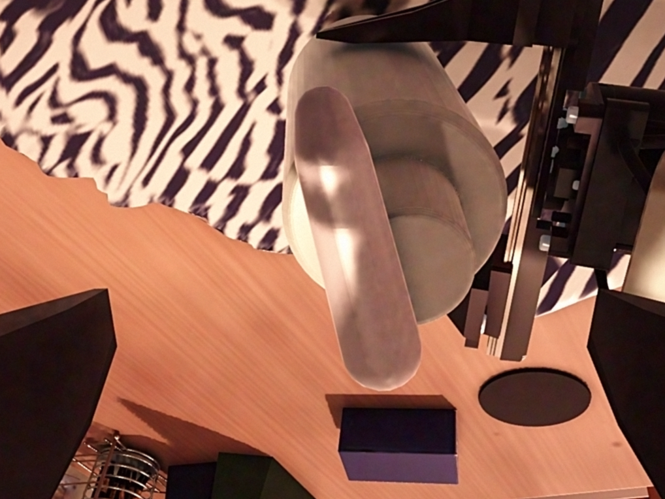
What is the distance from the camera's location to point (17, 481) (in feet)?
0.261

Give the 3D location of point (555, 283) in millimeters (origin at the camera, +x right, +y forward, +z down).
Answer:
(148, 474, 23)

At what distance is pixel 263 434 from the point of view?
72.6 cm

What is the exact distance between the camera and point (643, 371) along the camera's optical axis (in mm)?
89

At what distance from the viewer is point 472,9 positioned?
23.2 centimetres

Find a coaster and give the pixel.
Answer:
(551, 388)

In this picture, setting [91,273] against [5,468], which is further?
[91,273]

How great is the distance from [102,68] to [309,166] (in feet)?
0.873

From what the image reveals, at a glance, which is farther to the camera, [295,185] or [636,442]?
[295,185]

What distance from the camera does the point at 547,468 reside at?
2.338 feet

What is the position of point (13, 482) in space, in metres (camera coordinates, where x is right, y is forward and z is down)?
(-0.035, 0.079, 0.026)

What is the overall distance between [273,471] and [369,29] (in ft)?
1.980

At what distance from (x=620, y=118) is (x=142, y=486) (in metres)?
0.704

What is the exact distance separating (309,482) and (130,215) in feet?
1.432

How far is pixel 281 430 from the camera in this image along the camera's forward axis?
2.344ft

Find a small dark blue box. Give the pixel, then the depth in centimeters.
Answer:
(368,432), 64.3 centimeters

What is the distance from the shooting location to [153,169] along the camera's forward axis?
1.371 ft

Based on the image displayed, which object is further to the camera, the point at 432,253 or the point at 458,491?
the point at 458,491

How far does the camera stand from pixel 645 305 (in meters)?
0.091
